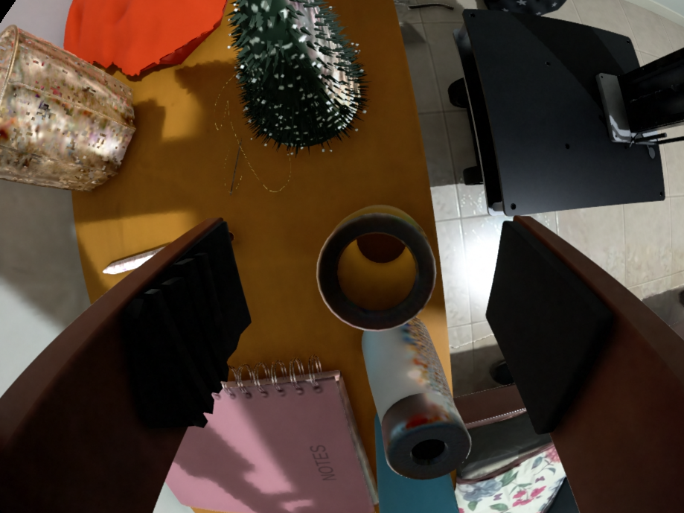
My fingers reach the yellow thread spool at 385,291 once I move 0.5 centimetres to the right, 3.1 centimetres down and 4.2 centimetres forward.
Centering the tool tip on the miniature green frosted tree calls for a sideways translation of 2.2 centimetres to the left.
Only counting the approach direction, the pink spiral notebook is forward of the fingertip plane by 5.0 centimetres.
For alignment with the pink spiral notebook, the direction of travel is left.
